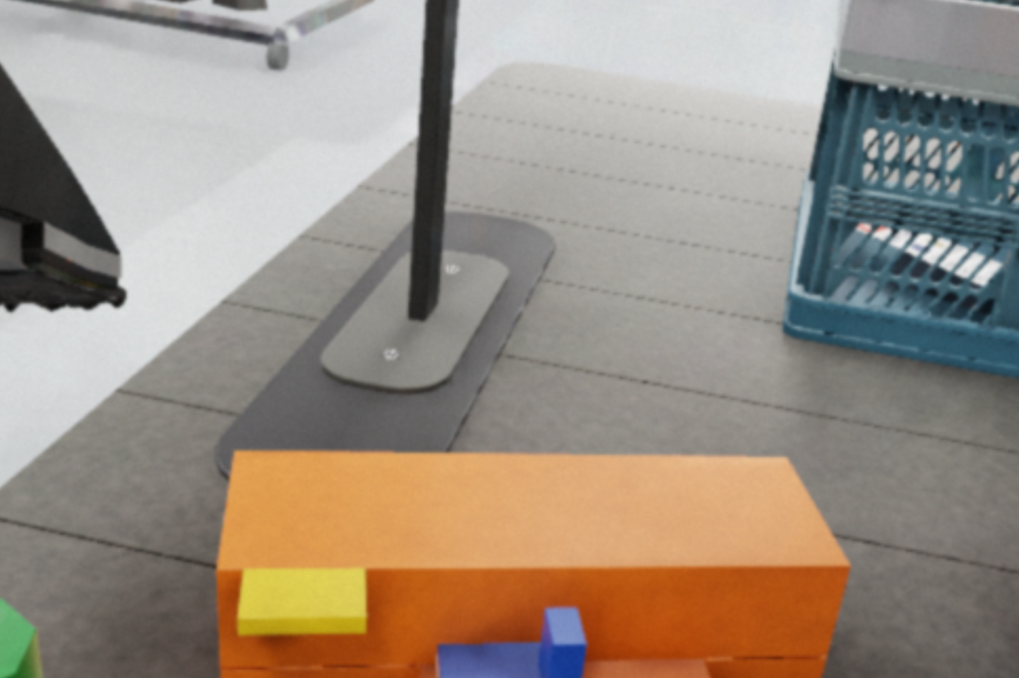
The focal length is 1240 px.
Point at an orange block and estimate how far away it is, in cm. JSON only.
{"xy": [512, 580], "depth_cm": 30.2}
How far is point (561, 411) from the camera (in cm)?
46.4
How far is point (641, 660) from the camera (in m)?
0.322
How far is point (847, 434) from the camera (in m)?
0.472
